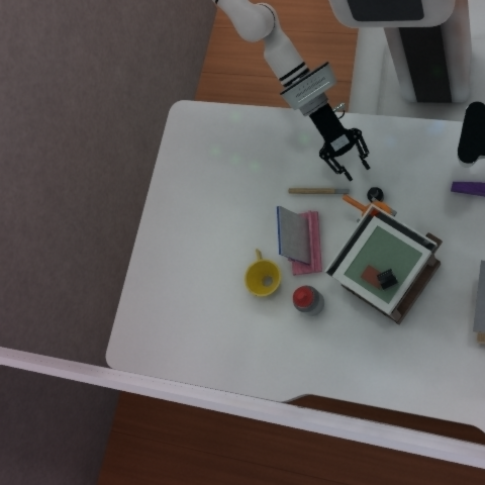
Looking at the picture, what's the actual width of the funnel at [252, 284]? Reply in plain English.
The funnel at [252, 284] measures 0.07 m across.
I want to know how far the rack is from the camera. Reply in plain English.
The image puts the rack at a depth of 1.40 m.
Kindly provide the distance between the stand at [418, 273] and the purple tapered block at [478, 188]. Reply in plain English.
The distance of the stand at [418, 273] from the purple tapered block at [478, 188] is about 0.23 m.
